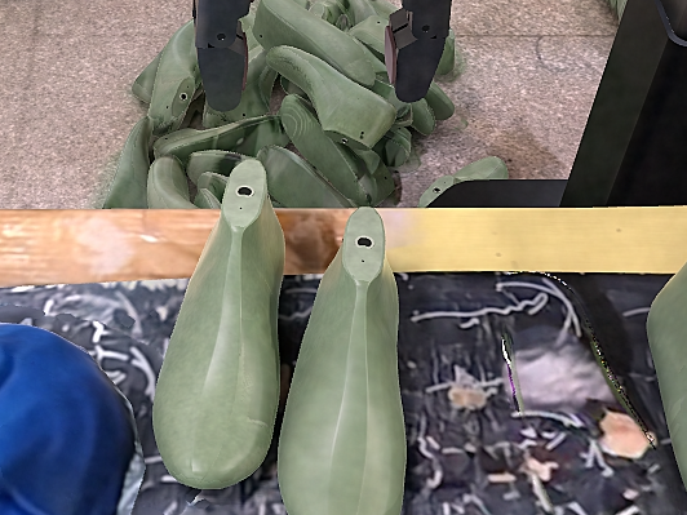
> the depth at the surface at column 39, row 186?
~198.9 cm
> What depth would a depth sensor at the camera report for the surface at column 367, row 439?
~75.2 cm
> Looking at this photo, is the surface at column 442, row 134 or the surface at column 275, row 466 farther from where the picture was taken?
the surface at column 442, row 134
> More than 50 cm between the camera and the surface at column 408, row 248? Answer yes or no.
yes
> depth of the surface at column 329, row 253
~93.2 cm
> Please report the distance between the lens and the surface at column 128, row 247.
~92.1 cm
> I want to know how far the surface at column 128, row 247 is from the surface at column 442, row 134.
~129.2 cm
